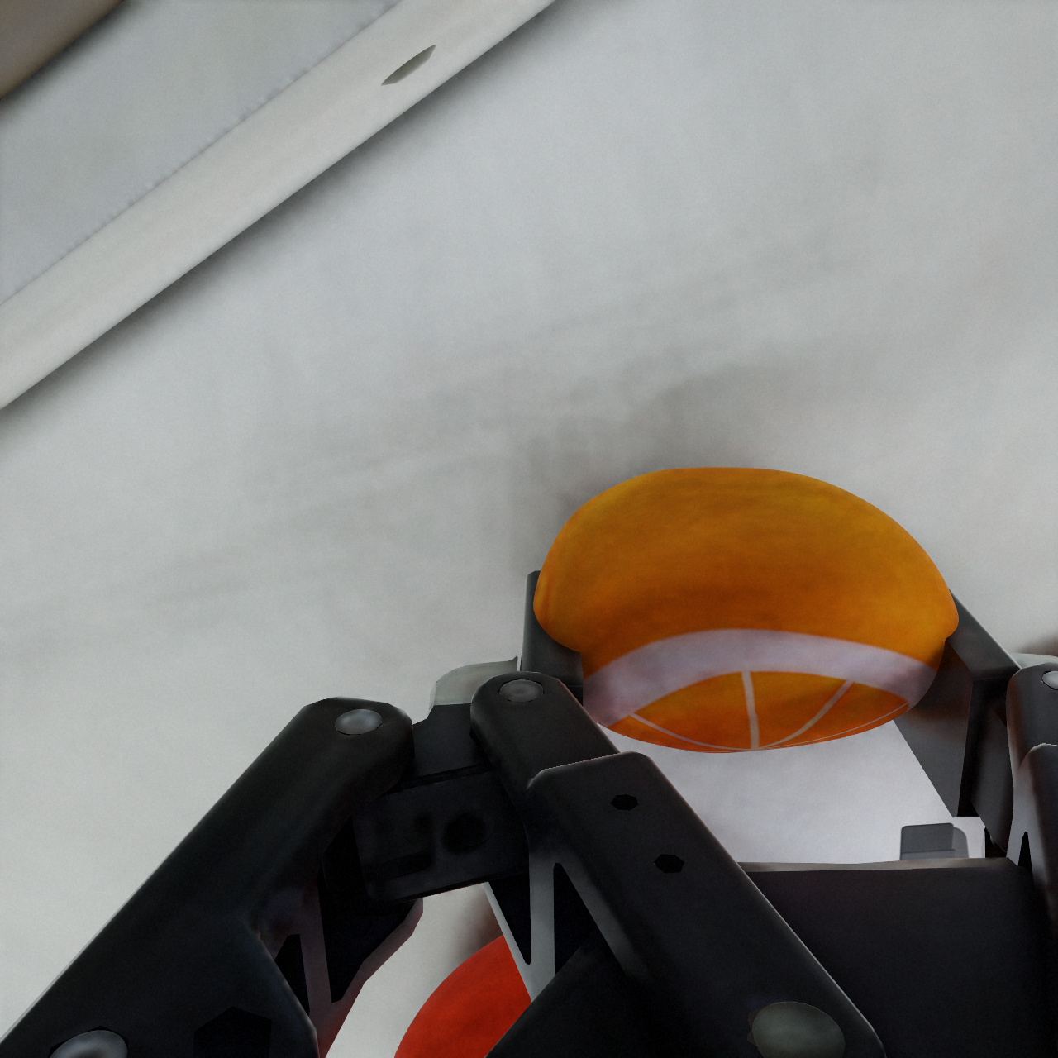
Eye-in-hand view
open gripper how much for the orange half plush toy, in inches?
1.5 inches.
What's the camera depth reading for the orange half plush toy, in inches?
5.3 inches.
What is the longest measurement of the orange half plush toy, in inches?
2.2 inches.
